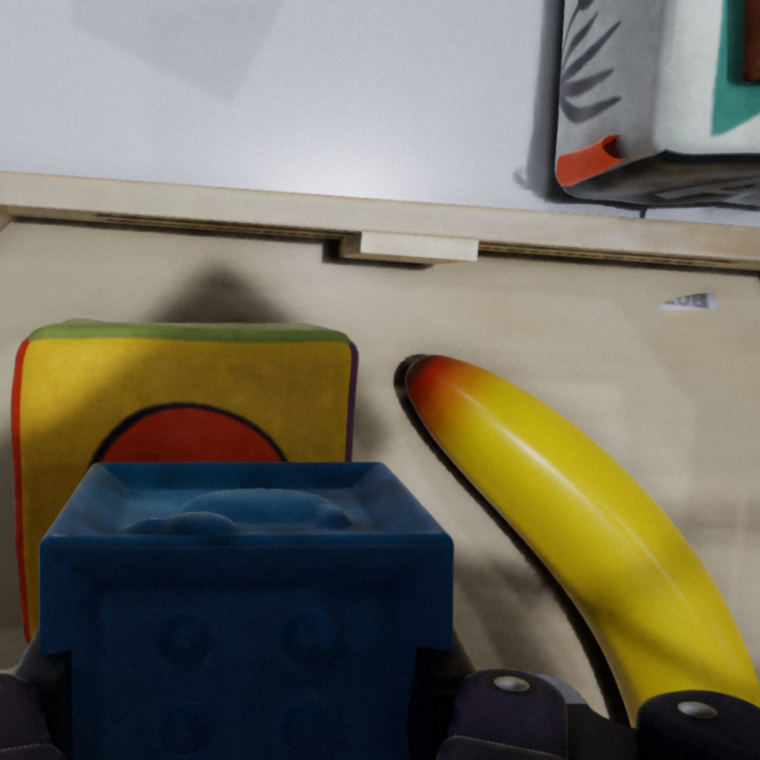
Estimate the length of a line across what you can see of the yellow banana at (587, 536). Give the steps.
Real size ≈ 3.5 cm
Endpoints: (546, 565), (649, 495)
Apparent size = √((649 - 546)² + (565 - 495)²) = 125 px
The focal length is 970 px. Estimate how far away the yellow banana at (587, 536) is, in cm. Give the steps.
Distance = focal length · real size / apparent size = 970 · 3.5 / 125 = 27.2 cm
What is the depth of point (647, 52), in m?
0.23
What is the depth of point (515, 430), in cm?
26.7
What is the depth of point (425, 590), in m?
0.13
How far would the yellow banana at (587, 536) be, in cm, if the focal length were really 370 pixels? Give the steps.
Distance = focal length · real size / apparent size = 370 · 3.5 / 125 = 10.4 cm
